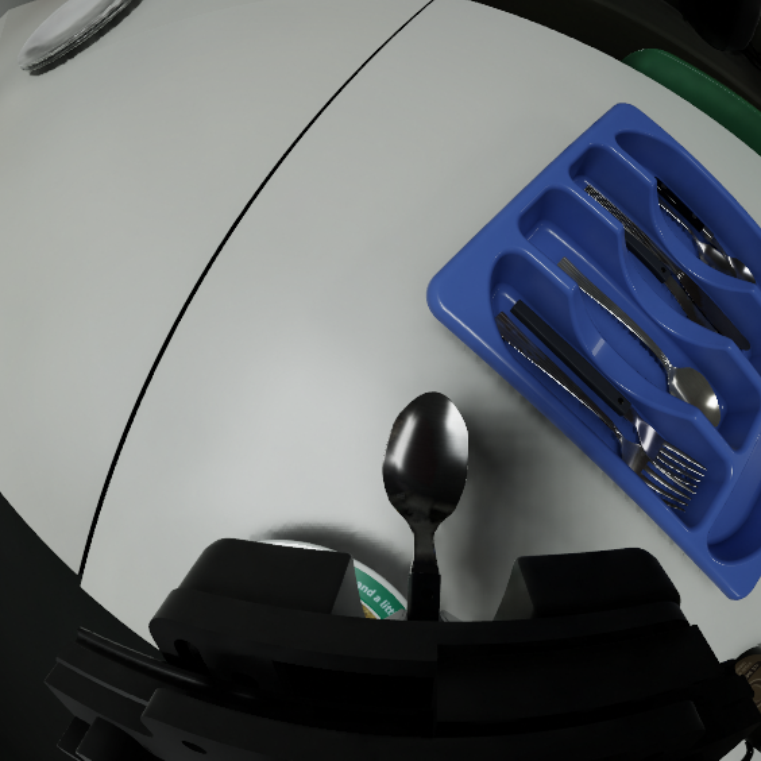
What forward advance puts the fingertips level with the steel teaspoon at (707, 255)?
Projected onto the approach axis, the distance from the fingertips to the steel teaspoon at (707, 255) comes to 0.222 m.
Say which of the fork at (509, 331) and the knife at (660, 274) is closer to the gripper's fingertips.
Between the knife at (660, 274) and the fork at (509, 331), the end-of-arm tool is nearest to the fork.
how far to strafe and how far to raise or lower to aim at the steel teaspoon at (707, 255)
Getting the TCP in line with the steel teaspoon at (707, 255) takes 0.262 m right and 0.150 m up.
